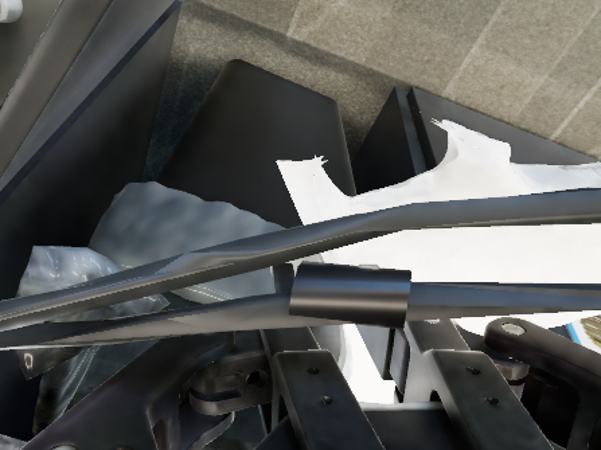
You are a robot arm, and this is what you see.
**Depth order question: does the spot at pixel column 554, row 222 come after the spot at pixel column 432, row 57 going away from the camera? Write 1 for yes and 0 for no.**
0

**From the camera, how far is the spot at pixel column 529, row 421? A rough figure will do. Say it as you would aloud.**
Nine centimetres

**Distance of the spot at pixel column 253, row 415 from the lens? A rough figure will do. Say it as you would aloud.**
Seventy-six centimetres

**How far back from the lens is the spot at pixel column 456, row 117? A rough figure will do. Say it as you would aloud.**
Ninety-one centimetres

